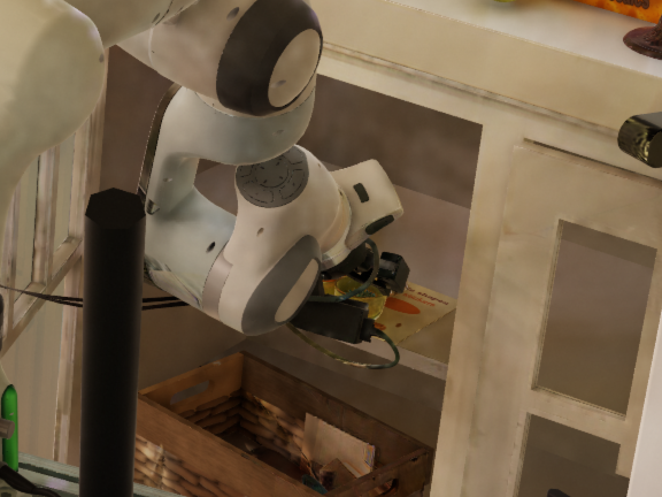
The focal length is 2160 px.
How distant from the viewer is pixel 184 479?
2.453 meters

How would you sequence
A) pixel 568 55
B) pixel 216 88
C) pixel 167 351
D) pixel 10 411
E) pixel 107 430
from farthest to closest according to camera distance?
pixel 167 351 → pixel 568 55 → pixel 216 88 → pixel 10 411 → pixel 107 430

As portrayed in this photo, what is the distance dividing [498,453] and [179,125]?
21.00 inches

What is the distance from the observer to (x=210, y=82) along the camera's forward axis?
1.686 metres

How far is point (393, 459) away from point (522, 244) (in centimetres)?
43.9

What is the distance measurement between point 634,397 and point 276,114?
510 mm

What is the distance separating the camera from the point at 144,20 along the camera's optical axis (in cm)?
156.3

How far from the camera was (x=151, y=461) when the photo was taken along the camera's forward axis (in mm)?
2484

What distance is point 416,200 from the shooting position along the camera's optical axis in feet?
8.749

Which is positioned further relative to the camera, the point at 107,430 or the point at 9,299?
the point at 9,299

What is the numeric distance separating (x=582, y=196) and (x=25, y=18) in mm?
831

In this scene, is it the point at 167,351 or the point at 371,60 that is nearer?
the point at 371,60

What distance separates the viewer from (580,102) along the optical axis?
203.6 centimetres

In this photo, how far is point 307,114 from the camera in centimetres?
187.3

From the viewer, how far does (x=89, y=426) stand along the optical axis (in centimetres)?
114.7

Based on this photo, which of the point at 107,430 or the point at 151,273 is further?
the point at 151,273

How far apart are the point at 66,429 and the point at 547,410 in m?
0.612

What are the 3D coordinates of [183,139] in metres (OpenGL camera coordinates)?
(-0.130, 0.096, -1.913)

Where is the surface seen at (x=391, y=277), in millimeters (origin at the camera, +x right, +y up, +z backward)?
(62, -30, -2207)

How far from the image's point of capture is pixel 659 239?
2.046 meters

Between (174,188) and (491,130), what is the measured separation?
331mm

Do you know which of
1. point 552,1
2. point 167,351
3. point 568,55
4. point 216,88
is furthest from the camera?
point 167,351

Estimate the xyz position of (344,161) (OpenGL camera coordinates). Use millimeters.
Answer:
(17, 110, -2739)
